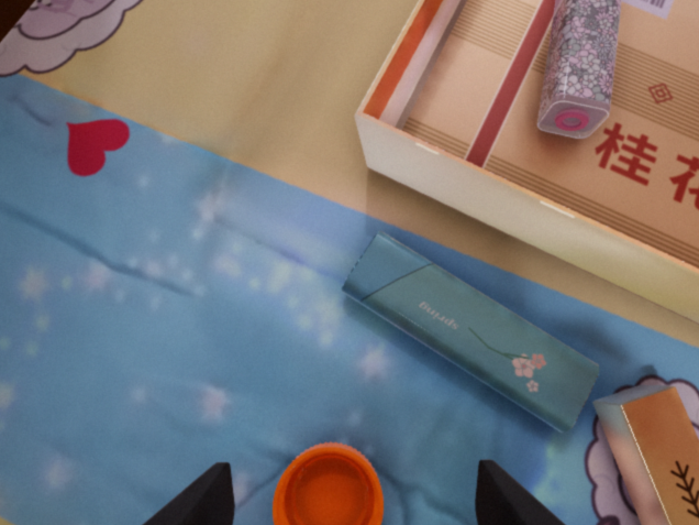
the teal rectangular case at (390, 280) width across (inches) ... 1
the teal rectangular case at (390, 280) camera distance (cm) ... 14
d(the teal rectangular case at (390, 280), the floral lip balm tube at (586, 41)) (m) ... 0.11
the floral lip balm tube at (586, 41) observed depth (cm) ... 16
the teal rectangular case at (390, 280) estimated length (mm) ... 81
